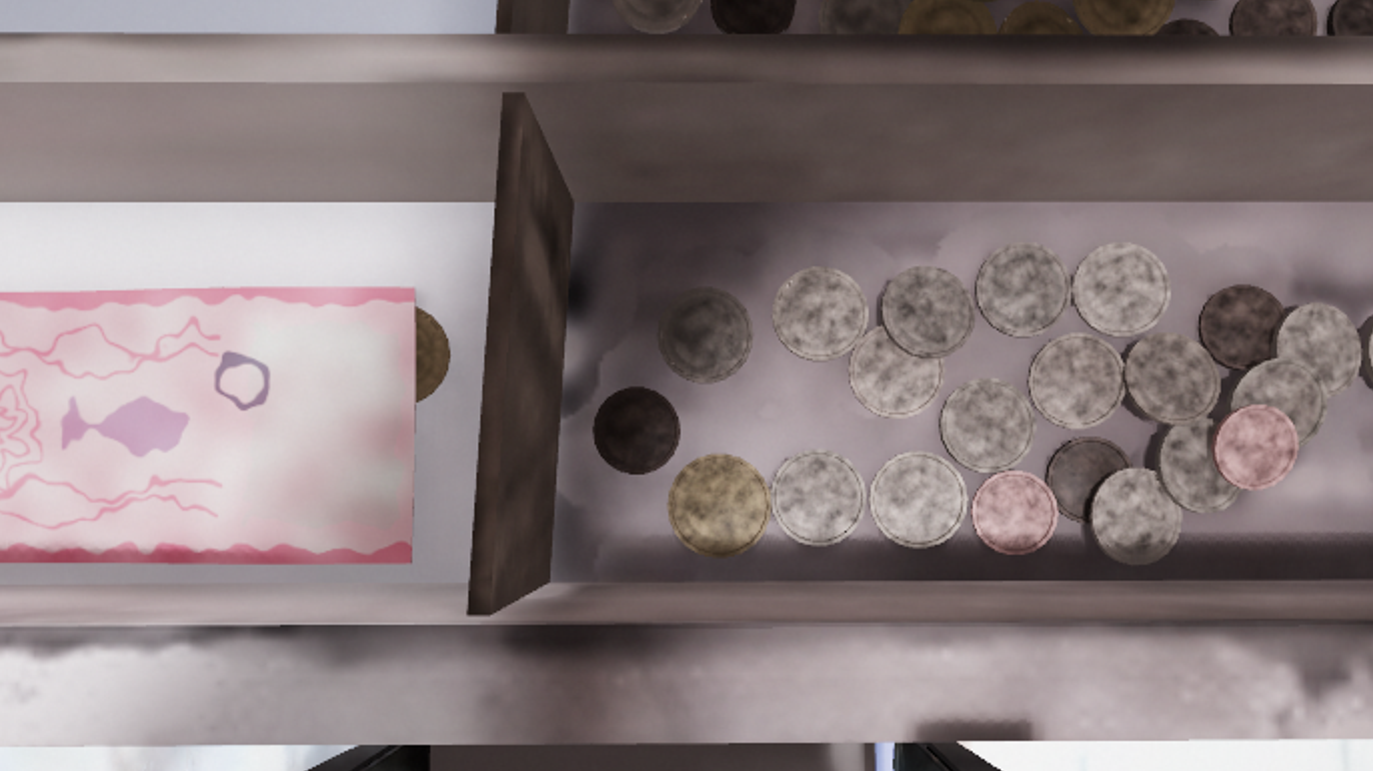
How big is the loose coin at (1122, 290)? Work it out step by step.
Real span ≈ 2.3 cm
Endpoints: (1073, 290), (1170, 290)
Span in the image = 1170 - 1073 = 97 px
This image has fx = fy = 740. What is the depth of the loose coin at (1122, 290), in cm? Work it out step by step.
Distance = focal length × real span / span in the image = 740 × 2.3 / 97 = 17.5 cm
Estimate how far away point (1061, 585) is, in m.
0.17
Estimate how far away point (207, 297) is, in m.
0.17
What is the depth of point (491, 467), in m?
0.13
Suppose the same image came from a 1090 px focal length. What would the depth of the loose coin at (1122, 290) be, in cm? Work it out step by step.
Distance = focal length × real span / span in the image = 1090 × 2.3 / 97 = 25.8 cm
